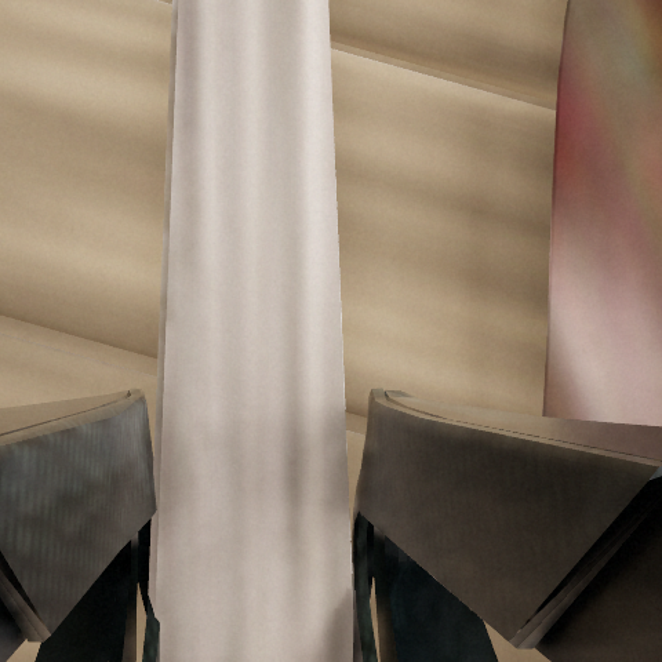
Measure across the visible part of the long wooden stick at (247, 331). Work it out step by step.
Real size ≈ 1.4 cm
Edge pixels: (158, 331), (341, 331)
Size in the image = 341 - 158 = 183 px
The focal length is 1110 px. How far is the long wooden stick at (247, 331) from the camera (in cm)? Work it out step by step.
Distance from the camera = focal length * real size / size in the image = 1110 * 1.4 / 183 = 8.5 cm
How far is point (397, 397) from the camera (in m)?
0.089
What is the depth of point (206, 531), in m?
0.082
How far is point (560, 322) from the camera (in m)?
0.115
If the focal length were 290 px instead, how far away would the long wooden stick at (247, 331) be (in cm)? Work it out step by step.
Distance from the camera = focal length * real size / size in the image = 290 * 1.4 / 183 = 2.2 cm
